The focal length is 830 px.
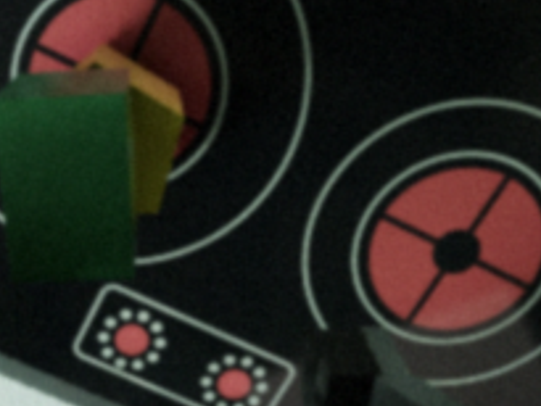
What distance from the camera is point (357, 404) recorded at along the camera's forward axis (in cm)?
15.4

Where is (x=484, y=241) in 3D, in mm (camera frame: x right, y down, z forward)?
(62, 12, 263)

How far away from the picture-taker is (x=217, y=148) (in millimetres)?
243

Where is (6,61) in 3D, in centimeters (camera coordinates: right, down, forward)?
(-7.4, -4.0, 22.7)

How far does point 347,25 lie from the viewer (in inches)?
9.39

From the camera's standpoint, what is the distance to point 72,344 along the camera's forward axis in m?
0.255

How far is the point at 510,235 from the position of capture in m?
0.263

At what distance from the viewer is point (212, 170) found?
0.245 meters

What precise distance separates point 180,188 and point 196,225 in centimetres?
1.2

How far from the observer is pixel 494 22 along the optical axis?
0.801 ft

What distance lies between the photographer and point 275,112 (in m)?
0.243

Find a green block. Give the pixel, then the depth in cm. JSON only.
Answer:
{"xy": [69, 130], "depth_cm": 16.0}
